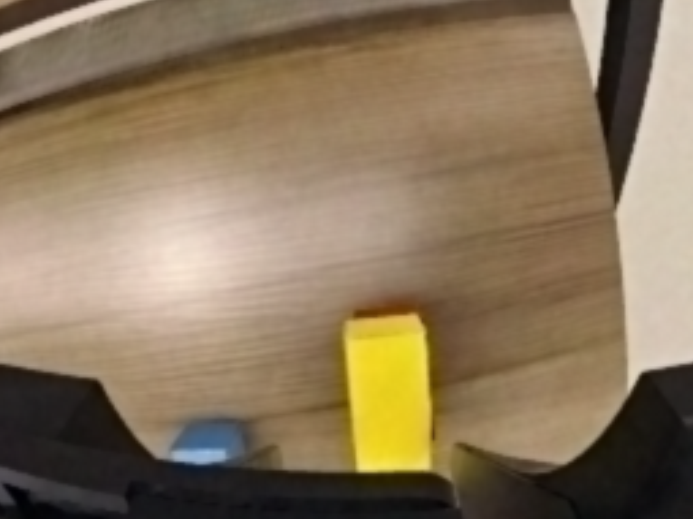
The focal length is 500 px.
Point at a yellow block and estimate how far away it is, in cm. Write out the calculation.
Position in the image: (400, 362)
Endpoints: (348, 395), (429, 391)
Span in the image = √((429 - 348)² + (395 - 391)²) = 81 px
Actual span ≈ 3.0 cm
Depth = focal length × actual span / span in the image = 500 × 3.0 / 81 = 18.5 cm
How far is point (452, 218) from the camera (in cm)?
23.2
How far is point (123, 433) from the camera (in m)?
0.055
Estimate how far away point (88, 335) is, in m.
0.231
